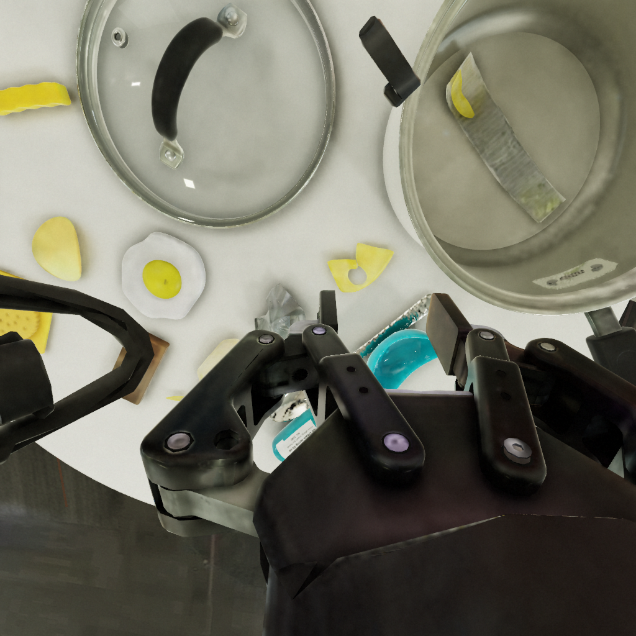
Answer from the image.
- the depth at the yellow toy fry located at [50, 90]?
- Depth: 23.3 cm.
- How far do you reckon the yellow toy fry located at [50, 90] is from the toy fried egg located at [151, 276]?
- About 13.3 cm.
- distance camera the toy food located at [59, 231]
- Estimated at 27.0 cm.
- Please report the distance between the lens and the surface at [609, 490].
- 7.4 cm from the camera.
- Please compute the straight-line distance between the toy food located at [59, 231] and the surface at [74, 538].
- Somewhere around 167.0 cm.
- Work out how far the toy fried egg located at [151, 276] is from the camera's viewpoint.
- The depth is 27.6 cm.
